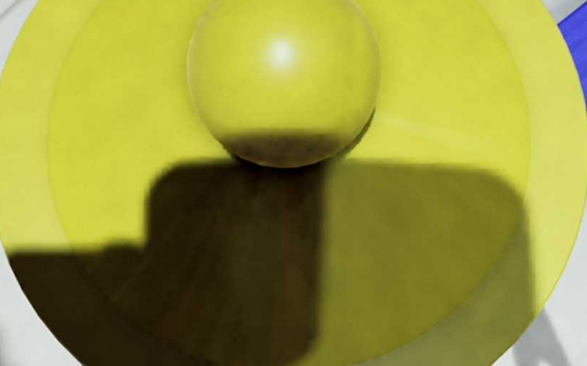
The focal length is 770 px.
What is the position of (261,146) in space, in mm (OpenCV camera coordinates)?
(-3, -3, 75)

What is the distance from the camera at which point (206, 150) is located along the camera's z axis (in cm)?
8.6

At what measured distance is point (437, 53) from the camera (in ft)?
0.305

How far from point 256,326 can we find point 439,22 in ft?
0.142

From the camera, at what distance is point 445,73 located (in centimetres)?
9.2

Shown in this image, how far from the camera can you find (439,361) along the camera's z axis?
0.285ft

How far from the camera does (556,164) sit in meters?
0.093

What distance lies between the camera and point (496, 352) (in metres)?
0.087

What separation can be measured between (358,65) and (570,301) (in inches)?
6.45

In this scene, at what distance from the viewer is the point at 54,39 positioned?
0.099 metres

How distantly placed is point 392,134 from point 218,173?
0.020 m

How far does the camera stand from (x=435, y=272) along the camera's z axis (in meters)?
0.088

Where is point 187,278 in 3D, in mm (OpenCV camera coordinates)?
(-12, 11, 87)

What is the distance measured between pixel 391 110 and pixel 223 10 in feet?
0.079

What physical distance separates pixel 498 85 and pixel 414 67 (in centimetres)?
1.2

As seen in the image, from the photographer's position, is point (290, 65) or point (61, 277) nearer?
point (290, 65)

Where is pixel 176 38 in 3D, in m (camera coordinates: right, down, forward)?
(-0.014, -0.017, 0.093)

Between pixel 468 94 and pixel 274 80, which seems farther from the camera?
pixel 468 94

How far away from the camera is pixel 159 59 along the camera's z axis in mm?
92

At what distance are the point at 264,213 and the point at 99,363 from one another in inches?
1.01
